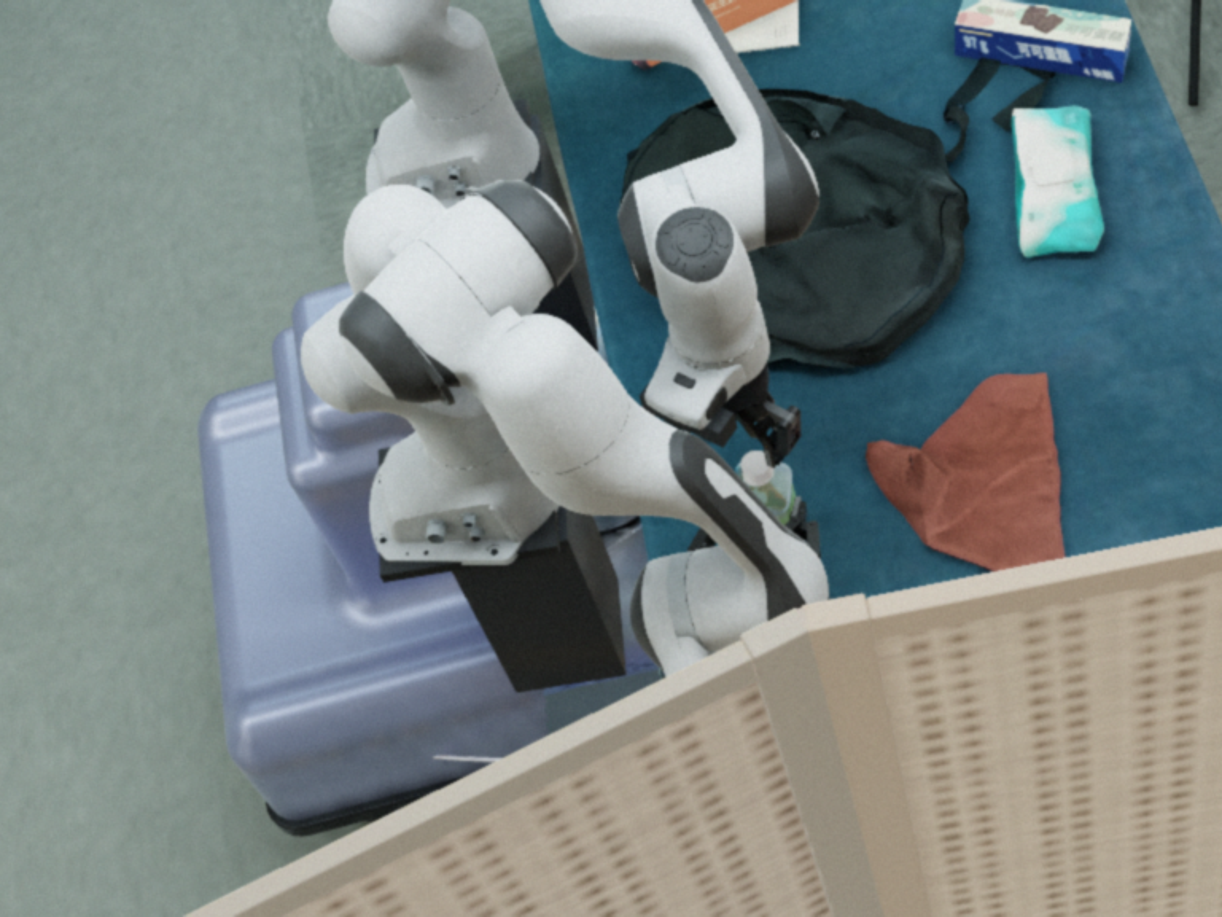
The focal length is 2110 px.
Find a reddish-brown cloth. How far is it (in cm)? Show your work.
Location: (976, 484)
Endpoints: (881, 488), (1057, 464)
Apparent size = √((1057 − 881)² + (488 − 464)²) = 178 px
Actual size ≈ 18.7 cm
Distance from the camera = focal length × actual size ÷ apparent size = 2110 × 18.7 ÷ 178 = 221.7 cm
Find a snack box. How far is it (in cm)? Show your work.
Location: (1101, 51)
Endpoints: (955, 23), (1129, 51)
Apparent size = √((1129 − 955)² + (51 − 23)²) = 176 px
Actual size ≈ 21.1 cm
Distance from the camera = focal length × actual size ÷ apparent size = 2110 × 21.1 ÷ 176 = 253.0 cm
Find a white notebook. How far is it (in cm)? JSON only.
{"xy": [783, 24], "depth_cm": 267.8}
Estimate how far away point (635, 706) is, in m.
1.09
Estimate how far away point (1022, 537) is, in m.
2.21
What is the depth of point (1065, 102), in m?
2.52
